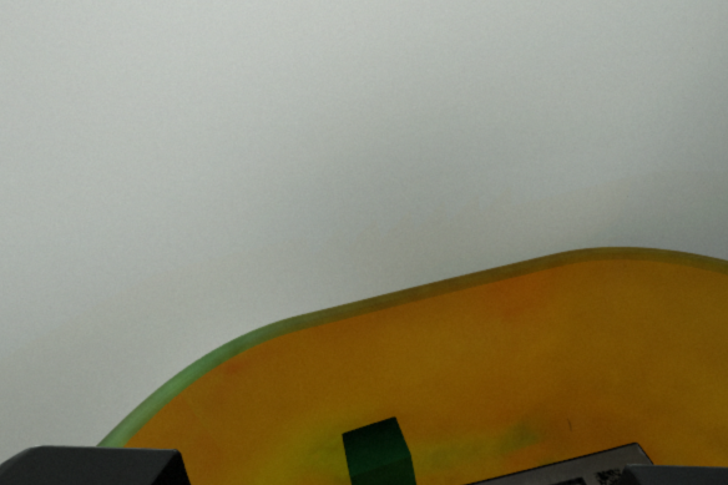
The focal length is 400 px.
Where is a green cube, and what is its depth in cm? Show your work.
Position in the image: (372, 456)
Endpoints: (350, 478), (412, 464)
Span in pixels = sqrt((412 - 350)**2 + (478 - 464)**2) = 64 px
Physical span ~ 2.9 cm
Depth = focal length * physical span / span in pixels = 400 * 2.9 / 64 = 18.1 cm
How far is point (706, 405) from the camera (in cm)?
19.6
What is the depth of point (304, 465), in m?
0.211
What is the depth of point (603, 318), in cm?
20.4
